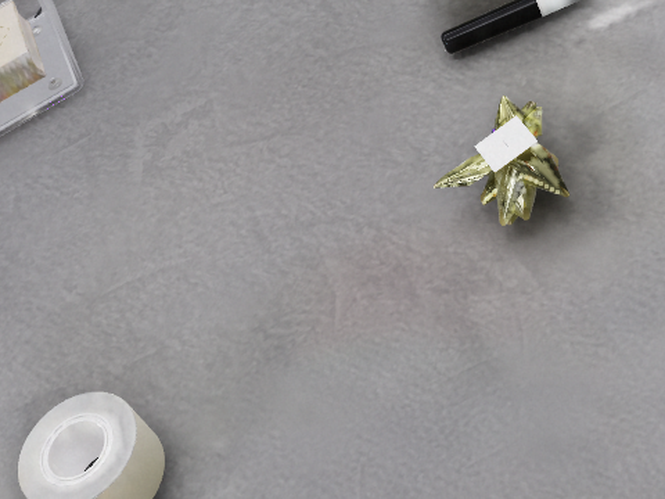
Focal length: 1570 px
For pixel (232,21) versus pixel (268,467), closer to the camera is pixel (268,467).
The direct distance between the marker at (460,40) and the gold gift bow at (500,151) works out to 9.8 cm.
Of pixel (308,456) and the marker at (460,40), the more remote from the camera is the marker at (460,40).
